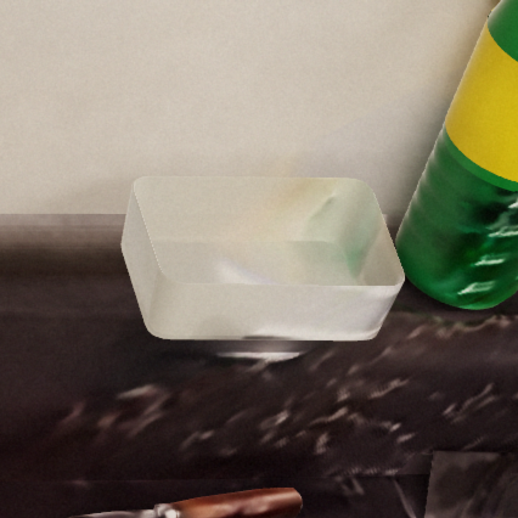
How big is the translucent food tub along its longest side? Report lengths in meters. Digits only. 0.17
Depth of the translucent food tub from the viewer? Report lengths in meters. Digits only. 1.23
